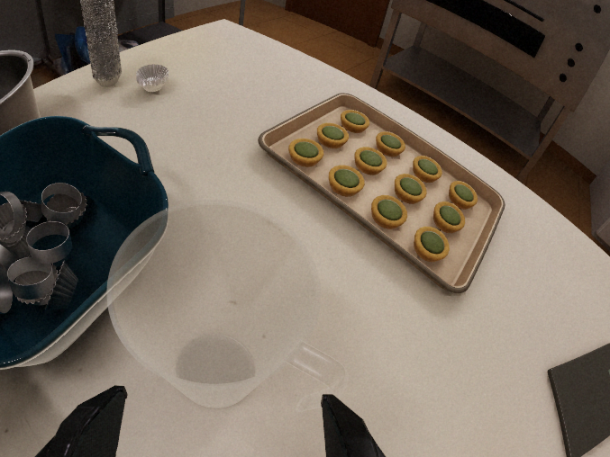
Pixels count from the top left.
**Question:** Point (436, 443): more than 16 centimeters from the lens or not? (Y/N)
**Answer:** Y

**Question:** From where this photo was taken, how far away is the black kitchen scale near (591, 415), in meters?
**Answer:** Somewhere near 0.314 meters.

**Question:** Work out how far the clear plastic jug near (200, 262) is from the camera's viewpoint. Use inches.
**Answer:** 8.8 inches.

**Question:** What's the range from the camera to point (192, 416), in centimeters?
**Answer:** 26.6 centimeters.

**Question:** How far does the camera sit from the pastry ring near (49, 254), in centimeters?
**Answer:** Around 27.3 centimeters.

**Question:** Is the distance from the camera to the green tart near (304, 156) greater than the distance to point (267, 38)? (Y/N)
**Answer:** N

